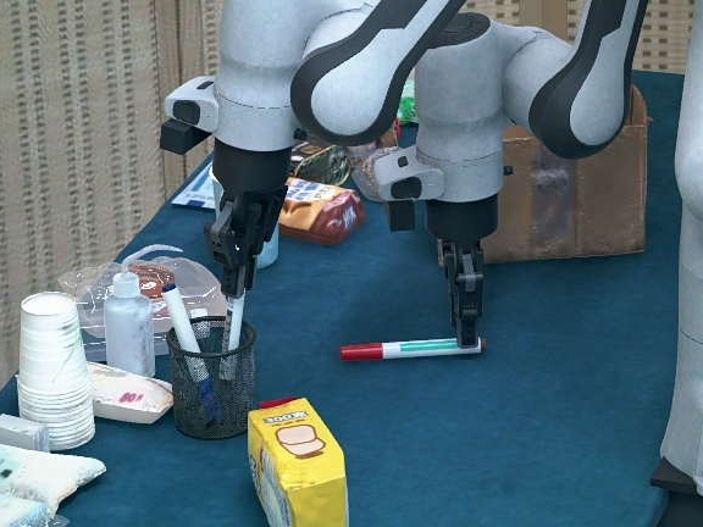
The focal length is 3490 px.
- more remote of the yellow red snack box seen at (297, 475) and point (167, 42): point (167, 42)
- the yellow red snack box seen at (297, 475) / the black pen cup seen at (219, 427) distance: 0.28 m
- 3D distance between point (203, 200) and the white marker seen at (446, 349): 0.48 m
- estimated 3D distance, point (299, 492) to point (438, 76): 0.50 m
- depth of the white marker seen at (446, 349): 3.61 m
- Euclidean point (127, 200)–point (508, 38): 1.31 m
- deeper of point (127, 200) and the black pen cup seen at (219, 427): point (127, 200)
